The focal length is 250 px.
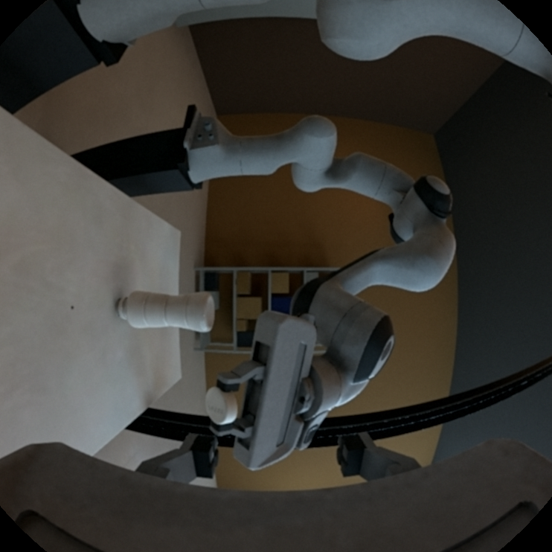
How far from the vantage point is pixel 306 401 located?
267 millimetres

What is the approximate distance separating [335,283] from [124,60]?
188.0 centimetres

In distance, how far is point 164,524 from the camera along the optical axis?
0.117 ft

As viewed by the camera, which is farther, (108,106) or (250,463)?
(108,106)

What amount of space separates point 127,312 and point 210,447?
337 millimetres

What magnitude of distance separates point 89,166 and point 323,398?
33.03 inches

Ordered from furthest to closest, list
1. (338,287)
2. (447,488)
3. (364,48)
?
(338,287)
(364,48)
(447,488)

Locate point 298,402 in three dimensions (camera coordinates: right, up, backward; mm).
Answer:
(28, -154, -270)

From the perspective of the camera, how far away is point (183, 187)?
65.7cm

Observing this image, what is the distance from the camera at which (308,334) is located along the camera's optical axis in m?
0.28

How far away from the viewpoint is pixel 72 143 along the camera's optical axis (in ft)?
2.56

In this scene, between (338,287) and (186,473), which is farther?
(338,287)

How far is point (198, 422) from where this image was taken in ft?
1.44

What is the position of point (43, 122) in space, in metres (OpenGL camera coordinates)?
(-0.988, 0.658, -0.554)

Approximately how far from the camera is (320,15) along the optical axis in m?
0.17

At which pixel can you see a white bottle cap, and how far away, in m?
(219, 408), 0.206 m

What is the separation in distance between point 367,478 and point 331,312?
0.27 m

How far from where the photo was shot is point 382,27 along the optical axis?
0.498 ft
